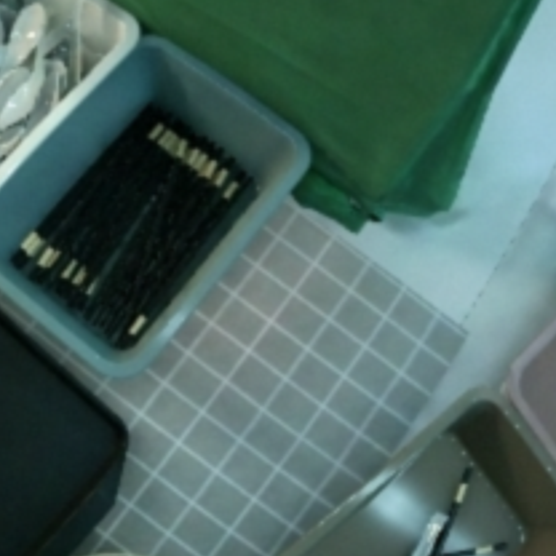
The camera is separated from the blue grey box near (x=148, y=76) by 0.72 m.
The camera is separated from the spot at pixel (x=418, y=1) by 0.42 m.
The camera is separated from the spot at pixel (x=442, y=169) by 0.64 m.
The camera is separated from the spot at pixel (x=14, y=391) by 0.65 m.
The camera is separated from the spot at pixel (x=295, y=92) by 0.63 m.
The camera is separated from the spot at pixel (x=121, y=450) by 0.64 m.
